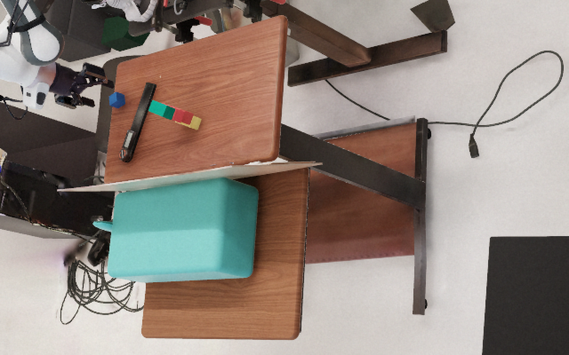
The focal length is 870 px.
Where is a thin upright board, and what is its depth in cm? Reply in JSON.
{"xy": [202, 176], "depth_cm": 198.5}
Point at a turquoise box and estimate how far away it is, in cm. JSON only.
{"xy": [204, 211], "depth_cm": 204.0}
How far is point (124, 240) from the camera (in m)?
2.206
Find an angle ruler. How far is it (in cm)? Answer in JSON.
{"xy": [127, 154], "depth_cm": 224.2}
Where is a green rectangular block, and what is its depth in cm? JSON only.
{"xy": [156, 106], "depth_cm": 205.2}
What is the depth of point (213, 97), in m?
2.105
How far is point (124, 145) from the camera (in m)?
2.254
